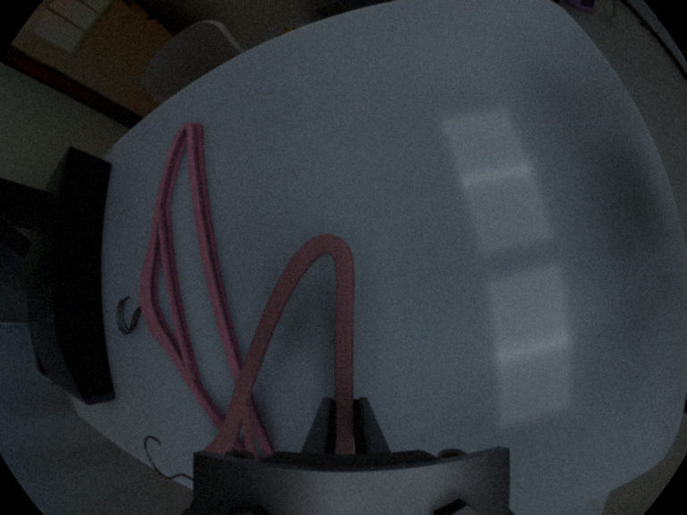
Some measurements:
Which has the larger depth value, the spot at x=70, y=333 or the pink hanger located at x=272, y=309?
the spot at x=70, y=333
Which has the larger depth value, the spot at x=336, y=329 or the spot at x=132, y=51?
the spot at x=132, y=51
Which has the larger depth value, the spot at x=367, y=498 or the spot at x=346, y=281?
the spot at x=346, y=281
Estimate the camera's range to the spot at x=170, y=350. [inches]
about 9.5 in
